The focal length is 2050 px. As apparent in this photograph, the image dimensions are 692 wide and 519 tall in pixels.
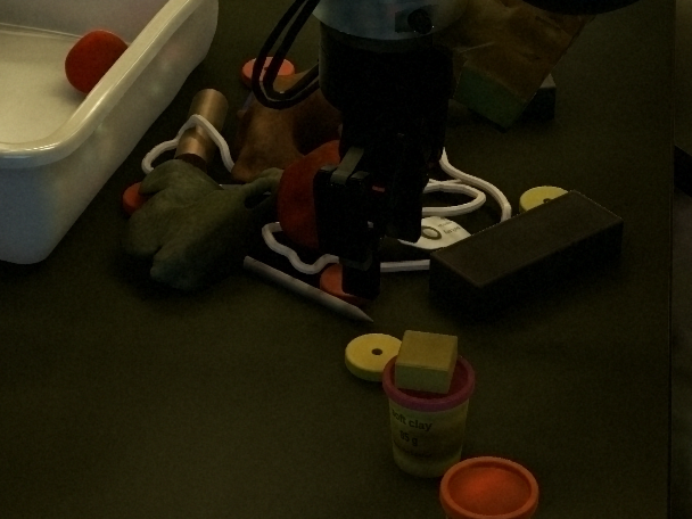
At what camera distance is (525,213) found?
1333mm

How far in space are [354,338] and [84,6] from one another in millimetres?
445

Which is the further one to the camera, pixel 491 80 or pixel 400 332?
pixel 400 332

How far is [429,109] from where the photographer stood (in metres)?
1.119

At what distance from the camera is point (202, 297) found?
1303mm

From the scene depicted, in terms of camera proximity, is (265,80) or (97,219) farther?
(97,219)

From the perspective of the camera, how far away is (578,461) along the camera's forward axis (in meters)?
1.168

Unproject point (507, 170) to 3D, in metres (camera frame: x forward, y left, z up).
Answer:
(1.431, -0.113, 0.063)

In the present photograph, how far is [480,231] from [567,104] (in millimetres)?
230

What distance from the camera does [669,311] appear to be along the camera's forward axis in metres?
1.291

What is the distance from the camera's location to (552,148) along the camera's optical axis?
145.6 centimetres

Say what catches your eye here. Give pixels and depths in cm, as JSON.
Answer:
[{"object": "yellow block", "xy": [419, 357], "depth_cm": 112.3}, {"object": "thin pointed rod", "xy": [283, 279], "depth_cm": 130.6}, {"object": "dark grey block", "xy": [470, 269], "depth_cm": 128.0}, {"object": "white cord", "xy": [449, 187], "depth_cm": 139.4}]

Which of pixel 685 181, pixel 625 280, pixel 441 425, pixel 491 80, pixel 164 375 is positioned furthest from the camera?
pixel 685 181

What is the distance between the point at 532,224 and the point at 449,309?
0.083 m

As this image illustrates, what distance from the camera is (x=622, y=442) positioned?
1.182 m

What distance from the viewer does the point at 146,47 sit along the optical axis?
136.5cm

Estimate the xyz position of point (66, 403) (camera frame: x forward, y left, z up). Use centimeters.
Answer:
(121.2, 16.5, -8.5)

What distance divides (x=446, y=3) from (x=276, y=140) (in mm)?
317
